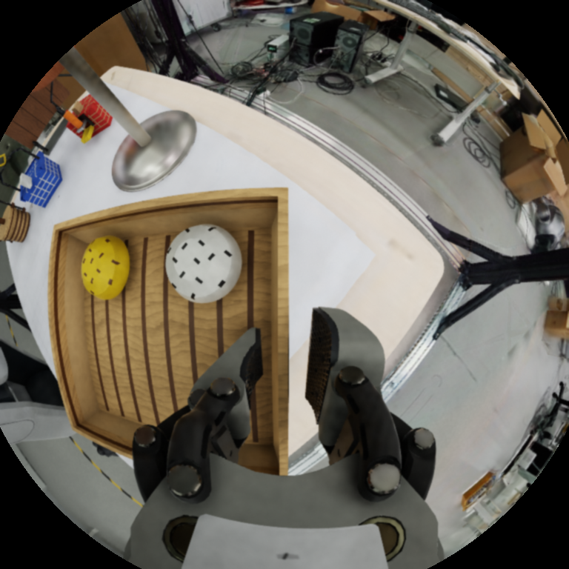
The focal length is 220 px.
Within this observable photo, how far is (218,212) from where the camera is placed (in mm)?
118

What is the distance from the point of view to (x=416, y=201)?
88.8 centimetres

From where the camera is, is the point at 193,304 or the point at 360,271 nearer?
the point at 193,304

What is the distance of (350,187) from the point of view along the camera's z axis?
0.829 ft

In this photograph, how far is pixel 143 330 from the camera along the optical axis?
0.438 ft

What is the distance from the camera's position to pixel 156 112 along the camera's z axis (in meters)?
0.236

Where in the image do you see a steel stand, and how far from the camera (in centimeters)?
(164, 143), 22.0 centimeters

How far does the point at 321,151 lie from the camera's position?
25.5cm

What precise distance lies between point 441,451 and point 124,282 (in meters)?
1.677

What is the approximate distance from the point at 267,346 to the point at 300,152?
24.8cm

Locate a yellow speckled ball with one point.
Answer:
(103, 270)

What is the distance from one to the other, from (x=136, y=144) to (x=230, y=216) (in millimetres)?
257

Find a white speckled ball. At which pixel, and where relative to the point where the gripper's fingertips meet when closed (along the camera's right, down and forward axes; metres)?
[198, 258], offset (-0.046, -0.040, -0.007)

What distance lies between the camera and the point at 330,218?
22.9 centimetres

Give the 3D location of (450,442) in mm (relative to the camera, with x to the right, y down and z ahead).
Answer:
(1050, 999, 839)

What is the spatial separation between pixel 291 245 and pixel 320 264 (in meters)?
0.036

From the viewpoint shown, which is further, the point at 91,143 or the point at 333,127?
the point at 333,127

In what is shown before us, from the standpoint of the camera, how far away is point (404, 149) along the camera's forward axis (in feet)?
2.949

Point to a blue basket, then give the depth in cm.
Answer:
(58, 181), 22.4 cm

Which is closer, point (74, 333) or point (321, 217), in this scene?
point (74, 333)

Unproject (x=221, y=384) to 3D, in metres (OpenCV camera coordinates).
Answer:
(-0.020, 0.031, 0.062)
